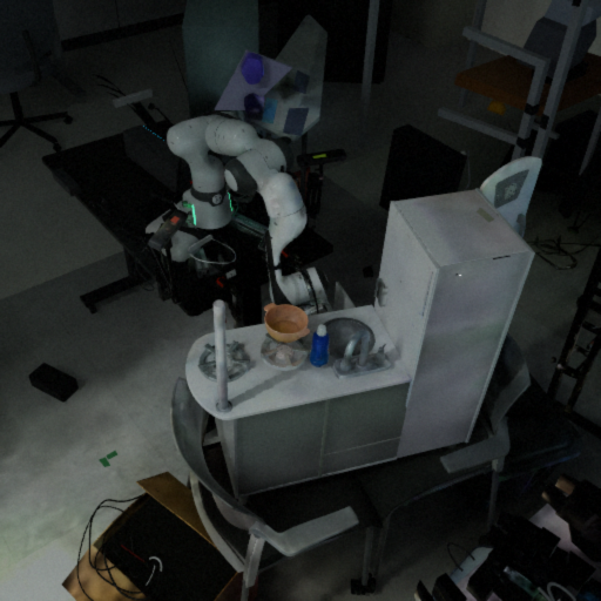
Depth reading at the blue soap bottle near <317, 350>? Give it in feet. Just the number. 5.9
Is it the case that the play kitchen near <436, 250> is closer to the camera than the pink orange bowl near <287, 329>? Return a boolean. True
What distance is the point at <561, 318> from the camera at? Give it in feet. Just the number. 10.9
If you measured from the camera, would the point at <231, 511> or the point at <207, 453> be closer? point at <231, 511>
